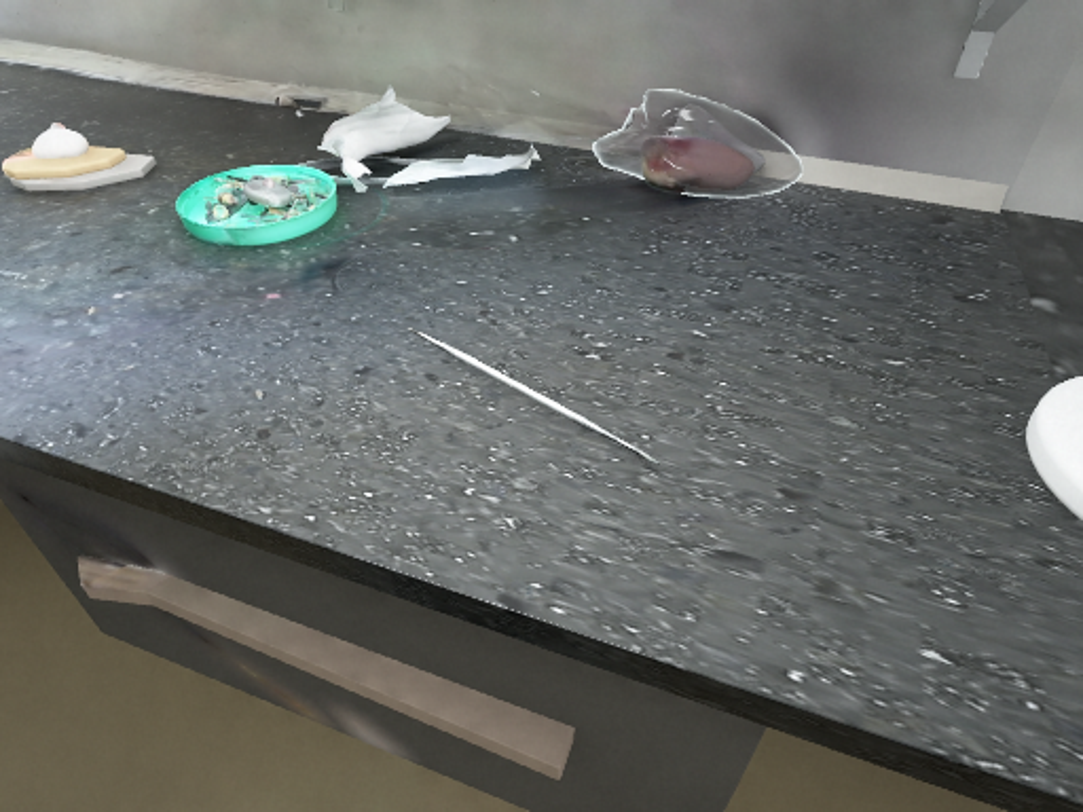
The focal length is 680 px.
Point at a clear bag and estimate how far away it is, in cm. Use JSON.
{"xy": [688, 144], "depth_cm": 53.8}
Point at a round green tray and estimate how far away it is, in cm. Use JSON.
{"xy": [314, 216], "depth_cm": 49.3}
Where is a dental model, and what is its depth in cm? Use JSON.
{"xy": [49, 161], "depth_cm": 55.3}
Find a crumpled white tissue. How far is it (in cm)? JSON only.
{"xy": [383, 123], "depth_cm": 58.2}
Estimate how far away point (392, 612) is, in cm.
33.3
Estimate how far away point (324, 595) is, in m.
0.35
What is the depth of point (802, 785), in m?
1.04
